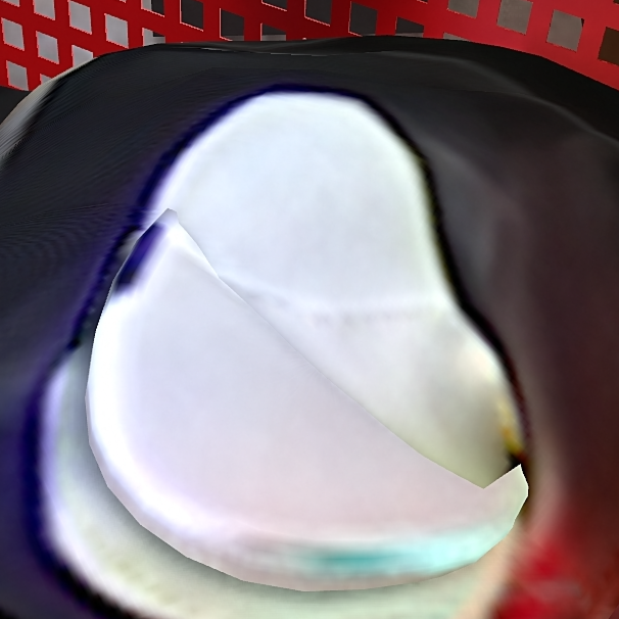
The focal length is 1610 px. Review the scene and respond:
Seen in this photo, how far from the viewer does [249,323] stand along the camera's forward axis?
38.4 centimetres

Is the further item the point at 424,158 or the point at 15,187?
the point at 15,187

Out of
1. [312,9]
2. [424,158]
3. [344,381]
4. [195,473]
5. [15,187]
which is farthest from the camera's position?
[312,9]

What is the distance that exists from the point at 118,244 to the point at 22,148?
67 millimetres

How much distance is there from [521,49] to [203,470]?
0.806 feet

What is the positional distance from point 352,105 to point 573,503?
114mm

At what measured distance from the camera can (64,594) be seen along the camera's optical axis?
355mm

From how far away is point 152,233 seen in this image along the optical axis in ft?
1.29

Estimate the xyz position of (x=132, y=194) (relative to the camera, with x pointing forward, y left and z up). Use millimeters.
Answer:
(407, 45, 29)

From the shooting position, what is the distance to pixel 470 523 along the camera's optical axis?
1.197ft

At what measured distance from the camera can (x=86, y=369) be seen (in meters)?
0.39

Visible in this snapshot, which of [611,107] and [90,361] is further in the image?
[611,107]

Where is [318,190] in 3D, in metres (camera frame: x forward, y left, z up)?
(0.397, -0.002, 0.029)

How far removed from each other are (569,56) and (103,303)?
0.711 ft

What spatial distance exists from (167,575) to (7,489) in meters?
0.04

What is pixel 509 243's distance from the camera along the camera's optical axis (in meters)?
0.41

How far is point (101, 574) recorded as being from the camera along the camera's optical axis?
360 millimetres

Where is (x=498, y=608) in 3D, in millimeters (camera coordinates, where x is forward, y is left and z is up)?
(367, -43, -68)

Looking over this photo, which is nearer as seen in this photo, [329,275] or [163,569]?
[163,569]

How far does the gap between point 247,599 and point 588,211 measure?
0.456ft

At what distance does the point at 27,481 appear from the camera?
0.37 metres

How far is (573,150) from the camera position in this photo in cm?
43.2

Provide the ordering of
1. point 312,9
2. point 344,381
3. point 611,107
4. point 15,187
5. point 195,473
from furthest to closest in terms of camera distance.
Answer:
point 312,9 → point 611,107 → point 15,187 → point 344,381 → point 195,473
